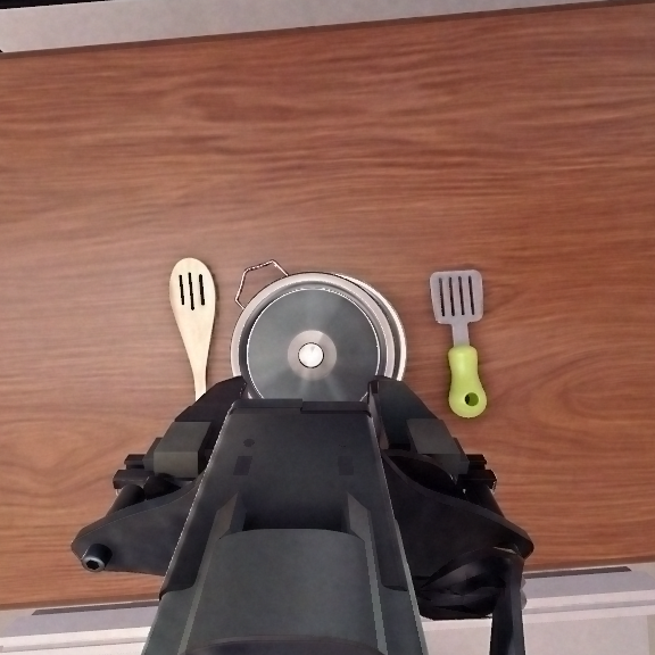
the spot at pixel [527, 317] depth:
0.282 m
distance from the spot at pixel [246, 445] to the spot at pixel [527, 317]:
0.266 m
range to the slotted spatula located at [461, 372]:
0.265 m
farther target (the spot at pixel [528, 225], the spot at pixel [470, 580]):
the spot at pixel [528, 225]
farther target (the spot at pixel [246, 445], the spot at pixel [466, 296]):
the spot at pixel [466, 296]
greater camera distance (the spot at pixel [346, 44], the spot at pixel [325, 305]):
the spot at pixel [346, 44]
the slotted spatula located at [461, 372] ↔ the light slotted wooden spoon located at [200, 338] distance:
0.177 m
